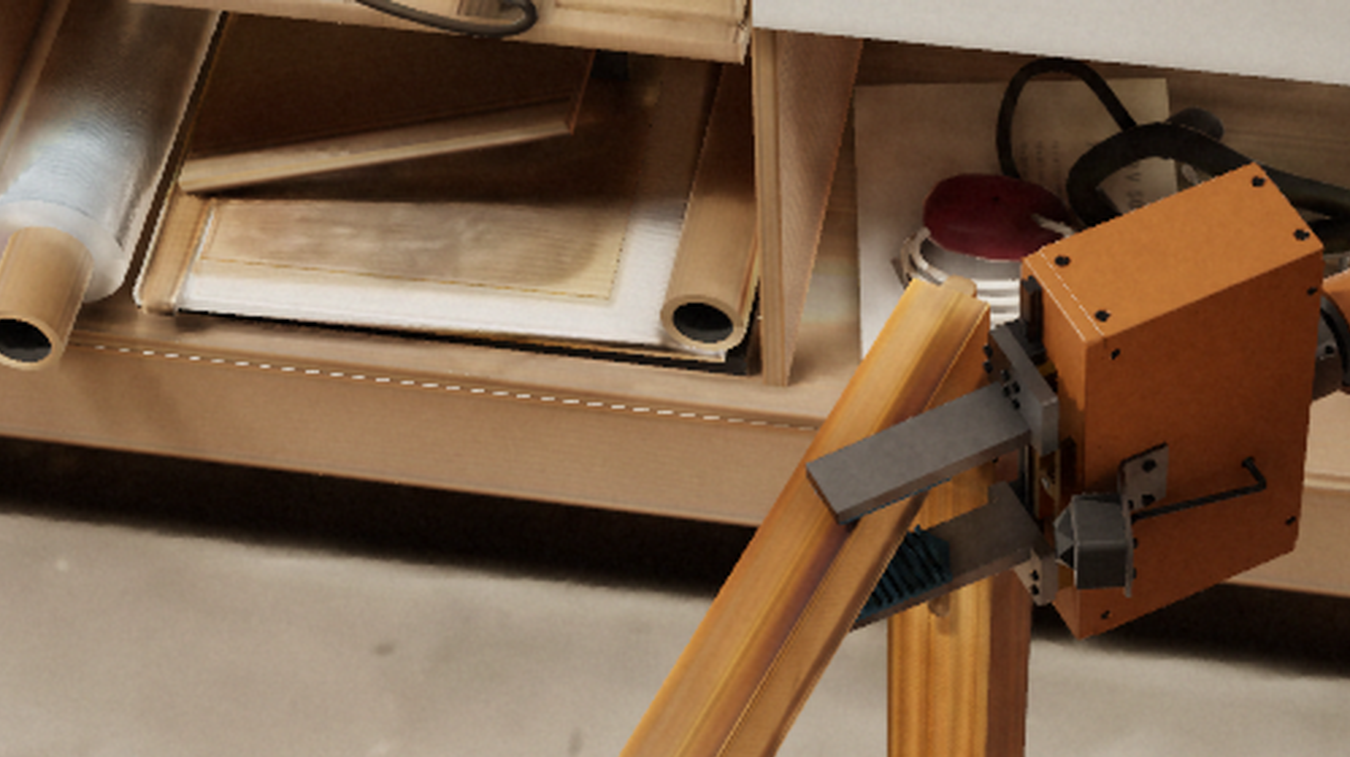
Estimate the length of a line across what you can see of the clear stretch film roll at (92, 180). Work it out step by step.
Actual size ≈ 9.1 cm
Edges: (11, 151), (151, 201)
Apparent size = √((151 - 11)² + (201 - 151)²) = 149 px
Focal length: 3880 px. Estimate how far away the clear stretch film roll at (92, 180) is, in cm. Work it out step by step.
Distance from the camera = focal length × actual size / apparent size = 3880 × 9.1 / 149 = 237.0 cm
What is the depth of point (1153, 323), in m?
1.230
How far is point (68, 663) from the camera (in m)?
2.570
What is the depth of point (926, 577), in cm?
129.9
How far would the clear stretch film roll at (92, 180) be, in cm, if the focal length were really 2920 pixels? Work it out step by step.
Distance from the camera = focal length × actual size / apparent size = 2920 × 9.1 / 149 = 178.3 cm
